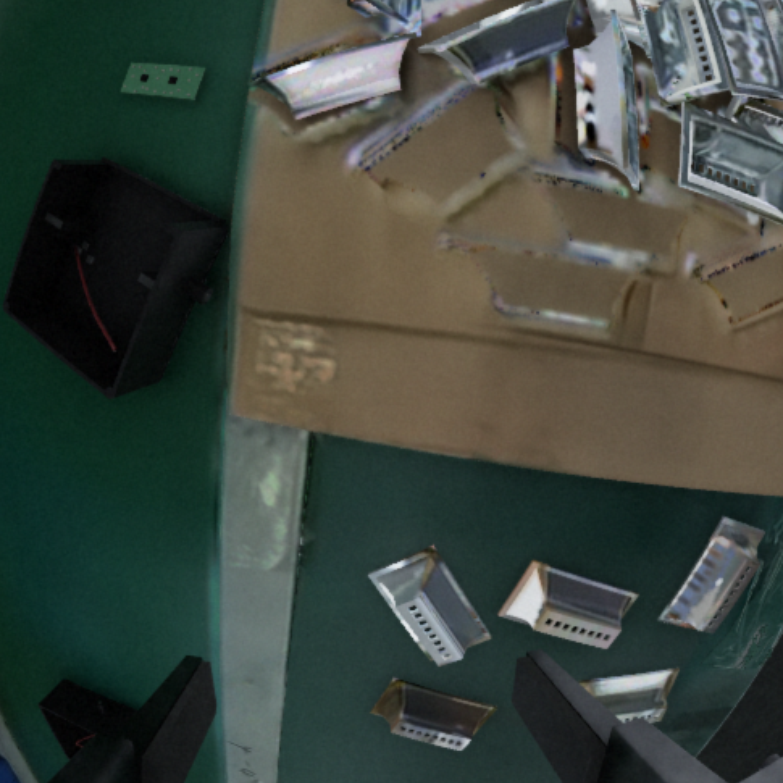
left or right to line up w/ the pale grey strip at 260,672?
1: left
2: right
1: left

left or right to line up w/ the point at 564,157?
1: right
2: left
1: right

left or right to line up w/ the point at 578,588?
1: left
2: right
2: right

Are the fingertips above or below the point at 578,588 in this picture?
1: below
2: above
1: below

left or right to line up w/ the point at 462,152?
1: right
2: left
1: right

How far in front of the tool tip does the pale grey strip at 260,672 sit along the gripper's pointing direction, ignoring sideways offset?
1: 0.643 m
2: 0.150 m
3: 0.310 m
2: 0.150 m

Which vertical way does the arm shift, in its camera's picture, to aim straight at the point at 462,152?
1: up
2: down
1: up

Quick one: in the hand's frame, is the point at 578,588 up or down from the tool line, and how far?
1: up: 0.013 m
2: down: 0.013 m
2: down: 0.013 m

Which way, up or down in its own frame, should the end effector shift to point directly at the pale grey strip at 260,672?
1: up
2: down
2: down

